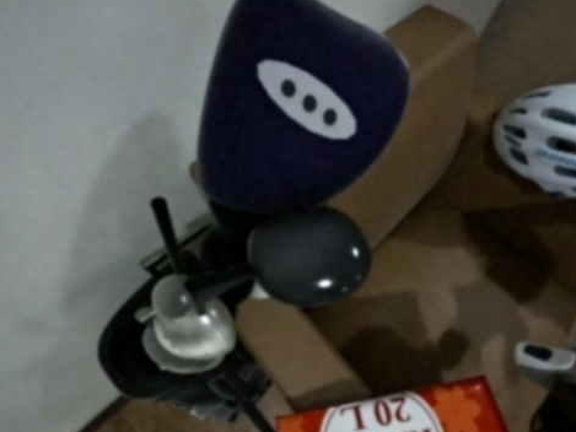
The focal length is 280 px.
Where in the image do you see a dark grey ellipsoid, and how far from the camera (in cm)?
[326, 244], 18.3 cm

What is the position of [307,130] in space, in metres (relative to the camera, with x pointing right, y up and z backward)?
(0.012, 0.052, -0.171)

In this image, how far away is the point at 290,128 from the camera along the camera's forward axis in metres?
0.17

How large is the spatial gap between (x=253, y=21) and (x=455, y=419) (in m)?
0.46

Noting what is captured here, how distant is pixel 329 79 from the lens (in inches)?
6.57

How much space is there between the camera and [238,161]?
186mm

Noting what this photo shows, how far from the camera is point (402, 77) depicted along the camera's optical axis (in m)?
0.18

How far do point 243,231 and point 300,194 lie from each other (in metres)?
0.07

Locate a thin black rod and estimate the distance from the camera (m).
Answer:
[166,230], 0.195 m

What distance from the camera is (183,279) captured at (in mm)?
267

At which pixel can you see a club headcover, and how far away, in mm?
(329,108), 167 mm

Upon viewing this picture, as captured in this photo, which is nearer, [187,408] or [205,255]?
[205,255]

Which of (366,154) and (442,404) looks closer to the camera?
(366,154)

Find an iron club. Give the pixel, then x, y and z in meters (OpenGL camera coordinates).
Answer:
[176,296], at (-0.102, -0.073, -0.258)

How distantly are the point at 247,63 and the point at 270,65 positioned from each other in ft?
0.05

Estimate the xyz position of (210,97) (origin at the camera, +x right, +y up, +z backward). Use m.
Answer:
(-0.054, 0.083, -0.197)

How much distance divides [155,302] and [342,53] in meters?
0.26

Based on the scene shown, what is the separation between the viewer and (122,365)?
14.81 inches

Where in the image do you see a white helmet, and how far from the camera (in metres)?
[558,112], 0.488 metres

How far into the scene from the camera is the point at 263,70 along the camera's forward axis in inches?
6.64

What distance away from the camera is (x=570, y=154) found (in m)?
0.47

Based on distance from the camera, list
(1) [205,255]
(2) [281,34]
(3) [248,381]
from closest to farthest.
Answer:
(2) [281,34] < (1) [205,255] < (3) [248,381]
